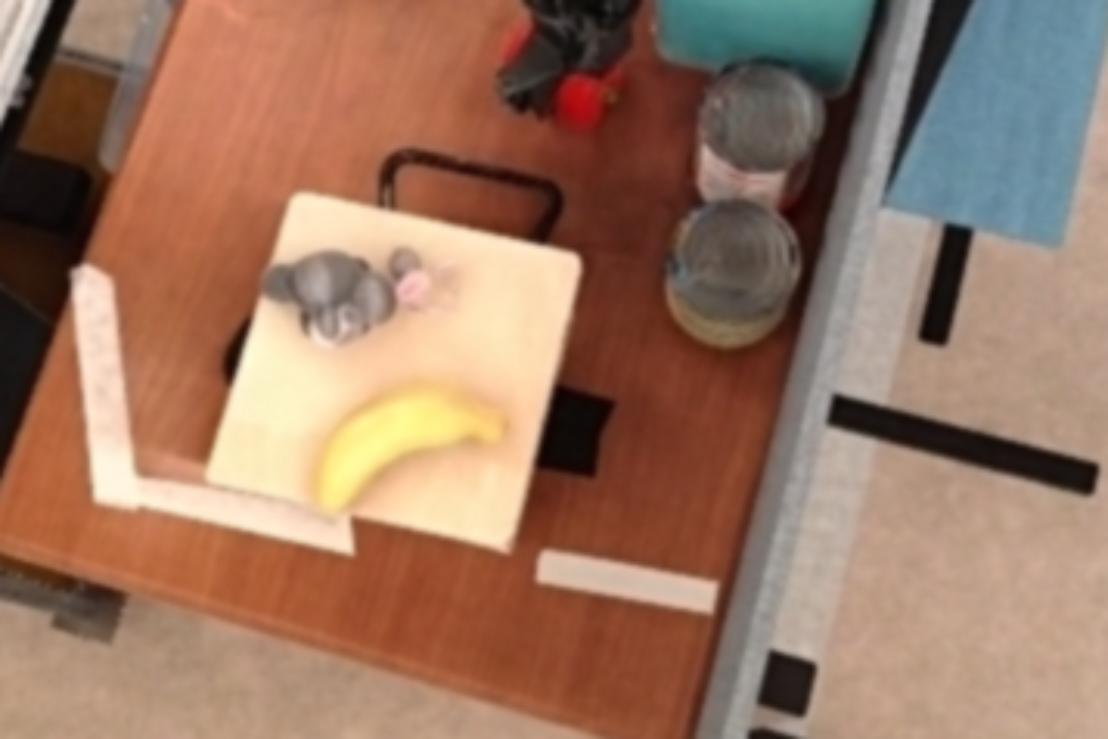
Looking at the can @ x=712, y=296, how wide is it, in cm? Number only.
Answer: 6.6
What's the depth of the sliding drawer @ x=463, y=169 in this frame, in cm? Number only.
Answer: 88.1
